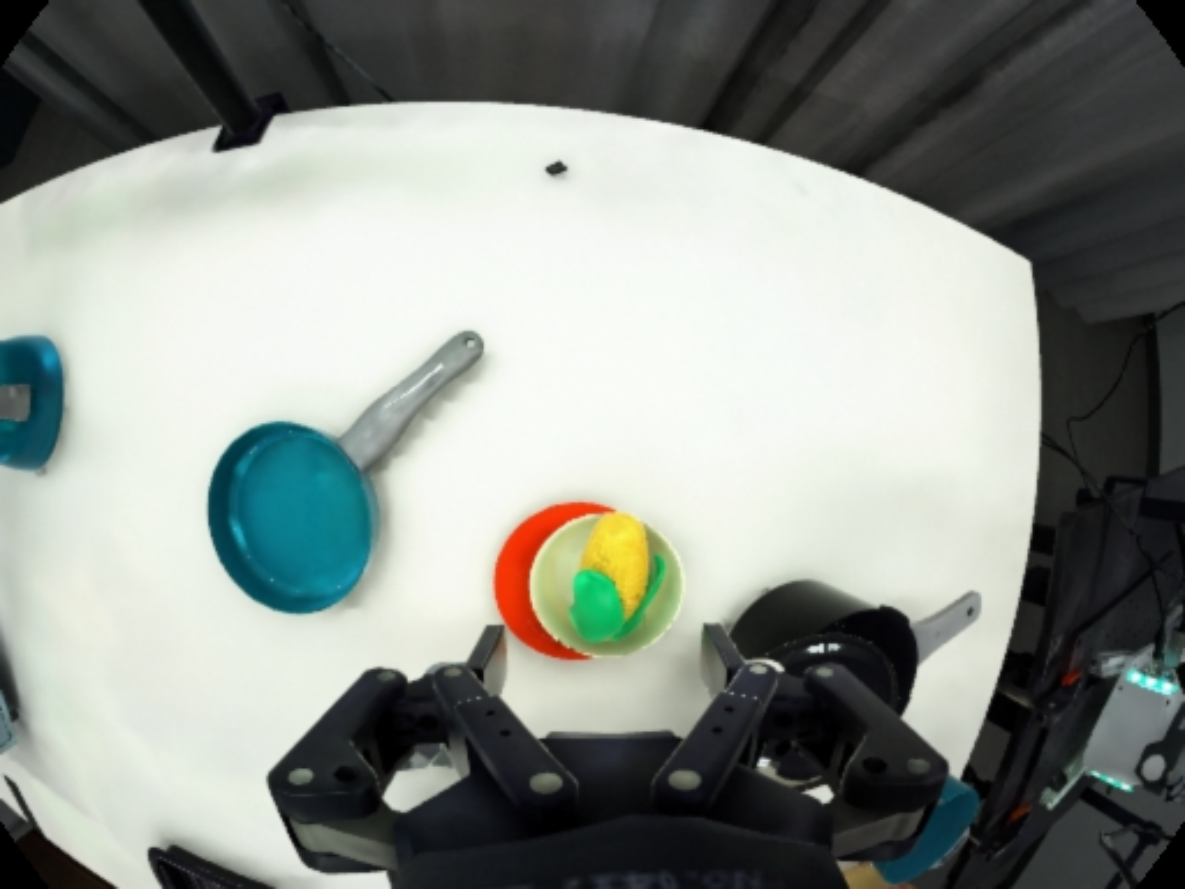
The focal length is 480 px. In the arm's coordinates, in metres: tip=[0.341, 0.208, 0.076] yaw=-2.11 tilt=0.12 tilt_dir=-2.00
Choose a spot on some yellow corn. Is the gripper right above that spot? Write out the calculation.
Yellow corn: pixel (626, 584)
Going straight down, the gripper lands at: (587, 596)
Gap right in the picture ≈ 0.019 m
Gap up in the picture ≈ 0.005 m
Picture right, in the arm's axes = (cos(yaw), sin(yaw)) = (cos(-2.11), sin(-2.11)) = (-0.513, -0.858)
Picture up, in the arm's axes = (-sin(yaw), cos(yaw)) = (0.858, -0.513)
Move = gap right × picture right + gap up × picture up = 0.019 × (-0.513, -0.858) + 0.005 × (0.858, -0.513) = (-0.005, -0.019) m
Goal = tip + move = (0.341, 0.208) + (-0.005, -0.019) = (0.336, 0.189) m
Length of the move = √((-0.005)² + (-0.019)²) = 0.01965 m
Lined up (within 0.02 m)? 0.01965 < 0.02, so yes
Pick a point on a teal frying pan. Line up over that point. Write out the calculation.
Teal frying pan: pixel (271, 505)
Going straight down, the gripper lands at: (587, 596)
Gap right in the picture ≈ -0.193 m
Gap up in the picture ≈ 0.035 m
Picture right, in the arm's axes = (cos(yaw), sin(yaw)) = (cos(-2.11), sin(-2.11)) = (-0.513, -0.858)
Picture up, in the arm's axes = (-sin(yaw), cos(yaw)) = (0.858, -0.513)
Move = gap right × picture right + gap up × picture up = -0.193 × (-0.513, -0.858) + 0.035 × (0.858, -0.513) = (0.129, 0.148) m
Goal = tip + move = (0.341, 0.208) + (0.129, 0.148) = (0.470, 0.356) m
Length of the move = √(0.129² + 0.148²) = 0.196 m
Lined up before the move (within 0.02 m)? 0.196 ≥ 0.02, so no
